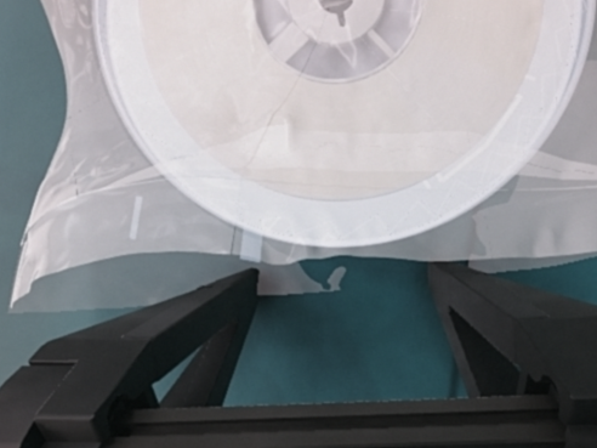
farther from lens, the point at (325,342) or the point at (129,330) = point at (325,342)
spatial distance the point at (325,342) to the point at (35,117) (centimeters) = 14.6
the point at (129,330) distance from the point at (119,357) (centimeters) = 1.2
